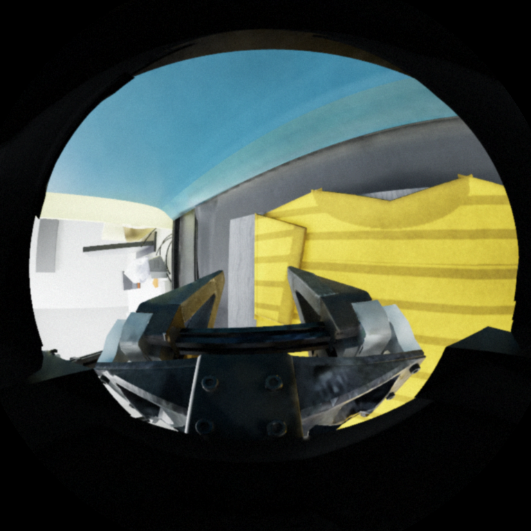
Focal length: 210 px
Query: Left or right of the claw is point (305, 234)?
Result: right
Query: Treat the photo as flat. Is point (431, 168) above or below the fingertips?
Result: above
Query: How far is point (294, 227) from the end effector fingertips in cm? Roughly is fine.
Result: 7
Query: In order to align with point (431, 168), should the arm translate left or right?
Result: right
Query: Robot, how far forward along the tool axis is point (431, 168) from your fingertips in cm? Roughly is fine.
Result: 7
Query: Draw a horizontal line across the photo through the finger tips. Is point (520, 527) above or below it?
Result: below
